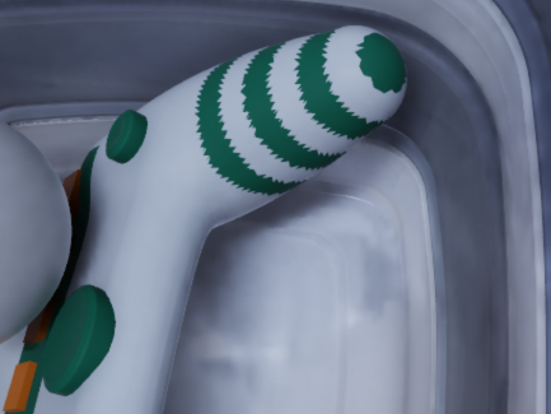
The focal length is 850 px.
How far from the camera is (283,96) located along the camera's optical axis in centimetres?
19.4

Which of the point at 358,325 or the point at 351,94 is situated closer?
the point at 351,94

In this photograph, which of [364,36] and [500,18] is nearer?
[500,18]

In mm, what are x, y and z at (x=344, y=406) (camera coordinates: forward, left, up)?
(253, -21, -60)

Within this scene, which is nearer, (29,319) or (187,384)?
(29,319)

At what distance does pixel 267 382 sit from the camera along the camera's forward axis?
0.256 m

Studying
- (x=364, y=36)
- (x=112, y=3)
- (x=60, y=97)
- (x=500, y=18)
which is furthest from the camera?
(x=60, y=97)

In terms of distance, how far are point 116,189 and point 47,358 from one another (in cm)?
4.6

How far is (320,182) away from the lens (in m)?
0.272

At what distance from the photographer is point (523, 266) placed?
0.532 feet

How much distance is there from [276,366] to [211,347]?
21mm

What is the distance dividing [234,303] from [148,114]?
0.239 ft

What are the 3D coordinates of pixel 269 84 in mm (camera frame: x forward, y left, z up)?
(196, 1, 28)

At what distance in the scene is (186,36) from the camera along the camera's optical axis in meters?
0.220

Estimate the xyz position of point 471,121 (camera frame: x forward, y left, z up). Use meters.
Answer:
(0.199, -0.046, 0.020)

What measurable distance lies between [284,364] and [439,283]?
2.25 inches

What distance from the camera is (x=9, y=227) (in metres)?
0.182

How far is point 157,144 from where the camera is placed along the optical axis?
211 mm

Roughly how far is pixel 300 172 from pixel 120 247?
0.047 meters

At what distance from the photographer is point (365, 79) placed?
188mm

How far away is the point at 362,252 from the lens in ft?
0.873

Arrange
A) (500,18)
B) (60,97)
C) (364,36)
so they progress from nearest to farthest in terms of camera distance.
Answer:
(500,18), (364,36), (60,97)

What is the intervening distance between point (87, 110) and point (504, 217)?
13.2 cm
